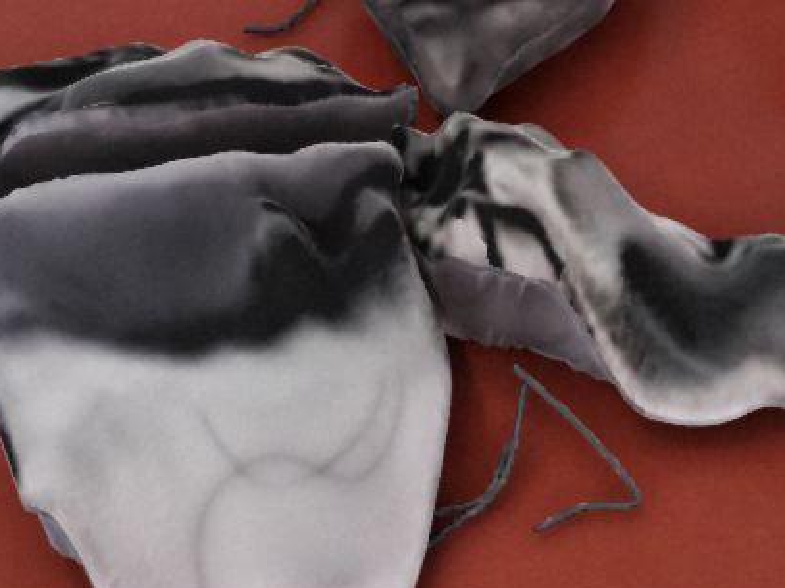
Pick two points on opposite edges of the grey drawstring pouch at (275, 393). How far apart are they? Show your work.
Actual span ≈ 12.8 cm
Endpoints: (6, 453), (448, 355)
Span in pixels = √((448 - 6)² + (453 - 355)²) = 453 px
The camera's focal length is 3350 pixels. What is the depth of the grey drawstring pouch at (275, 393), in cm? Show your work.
Distance from the camera = focal length × actual span / span in pixels = 3350 × 12.8 / 453 = 94.7 cm
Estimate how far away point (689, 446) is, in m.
0.98
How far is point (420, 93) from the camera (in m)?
1.04
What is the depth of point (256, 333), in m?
0.93
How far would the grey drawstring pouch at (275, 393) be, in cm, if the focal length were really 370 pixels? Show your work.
Distance from the camera = focal length × actual span / span in pixels = 370 × 12.8 / 453 = 10.5 cm
